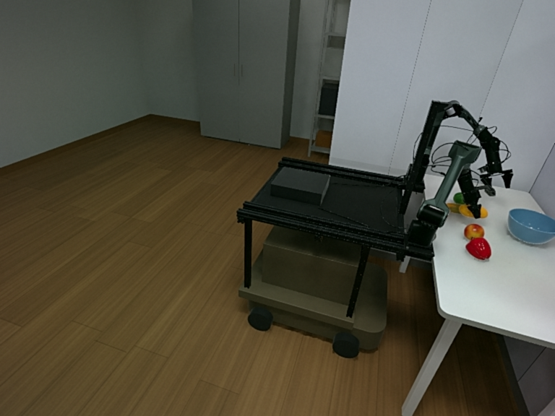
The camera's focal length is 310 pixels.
Which is the closer of the two, the dark box at (314, 195) or the red bell pepper at (481, 244)? Answer in a sentence.
The red bell pepper is the nearer one.
quick q: point (431, 391) farther from cam than the blue bowl at (520, 227)? Answer yes or no.
yes
Find the distance between the dark box at (314, 195) and point (361, 404). (in m) Answer in a sentence.
The distance is about 1.02 m.
Guess how far point (501, 136) is from the lens. (in m) Answer in a sentence.
I'd estimate 1.78 m.
How do point (406, 285) and point (332, 309) compare, which is closer to the camera? Tell me briefly.
Point (332, 309), it seems.
Could you check which is nearer to the camera, point (223, 273) or point (420, 107)? Tell me briefly.
Point (420, 107), I think.
Tell me the distance from the viewpoint to point (361, 404). (in m) Answer in a sentence.
Point (361, 404) sits about 1.50 m away.
